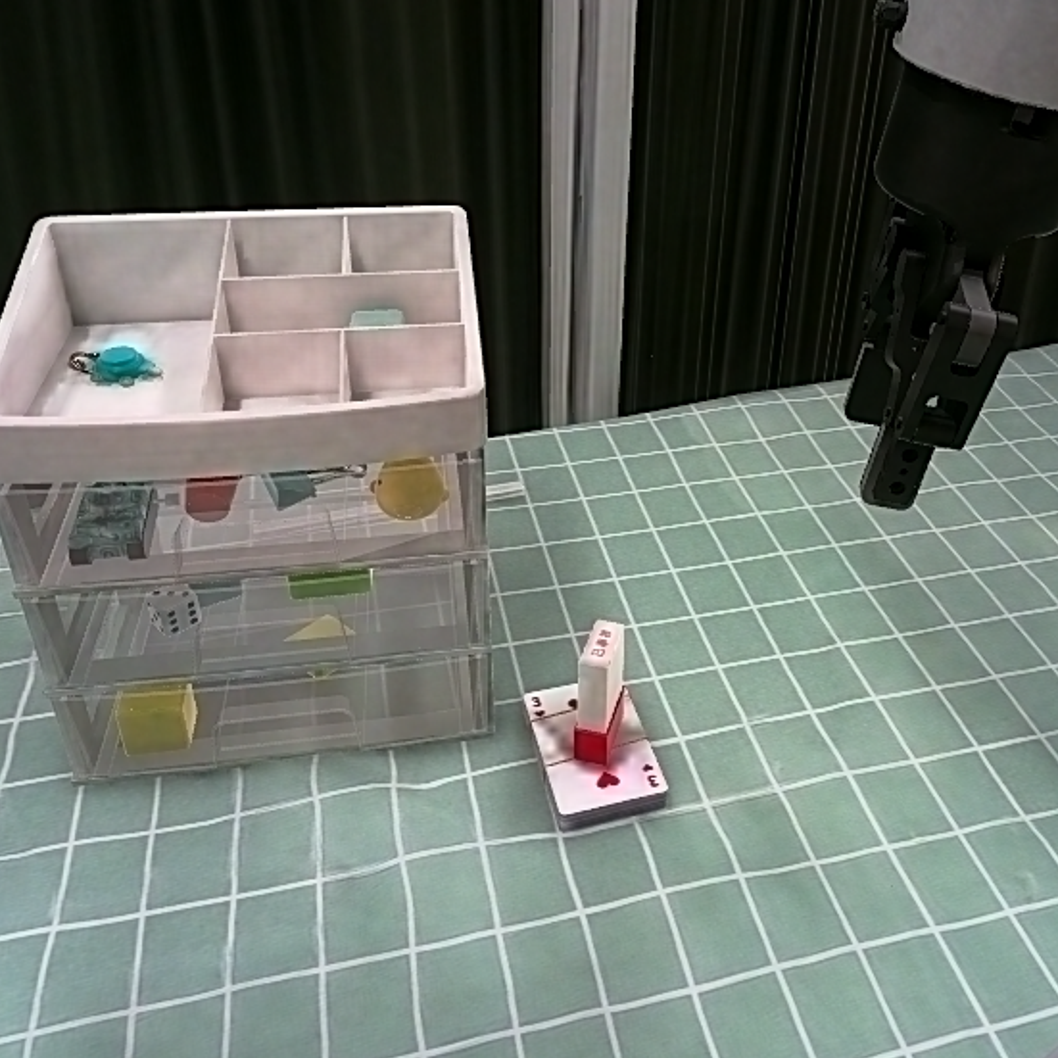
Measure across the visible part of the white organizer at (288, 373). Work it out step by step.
Actual size: about 28.2 cm
Edges: (204, 213), (265, 761)
Size in the image = sqrt((265 - 204)^2 + (761 - 213)^2) = 551 px
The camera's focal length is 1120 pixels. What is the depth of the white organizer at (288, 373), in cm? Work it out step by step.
Depth = focal length * actual size / size in the image = 1120 * 28.2 / 551 = 57.3 cm
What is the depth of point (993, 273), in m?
0.41
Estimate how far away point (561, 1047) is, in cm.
45.5
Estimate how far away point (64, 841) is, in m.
0.53
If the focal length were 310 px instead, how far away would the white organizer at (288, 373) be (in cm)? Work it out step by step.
Depth = focal length * actual size / size in the image = 310 * 28.2 / 551 = 15.9 cm
